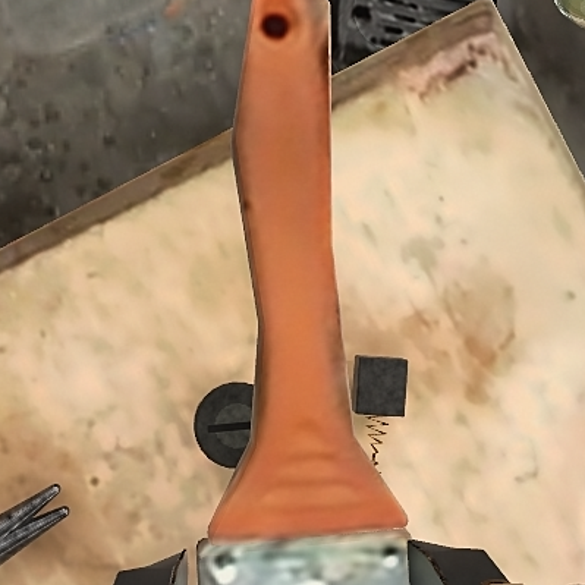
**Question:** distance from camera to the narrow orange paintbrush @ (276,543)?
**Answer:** 8.7 inches

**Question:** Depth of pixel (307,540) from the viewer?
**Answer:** 8.7 inches

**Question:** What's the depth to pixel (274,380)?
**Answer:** 8.6 inches

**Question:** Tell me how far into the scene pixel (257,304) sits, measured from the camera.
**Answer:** 8.7 inches

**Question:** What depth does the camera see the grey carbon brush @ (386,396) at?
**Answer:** 10.8 inches

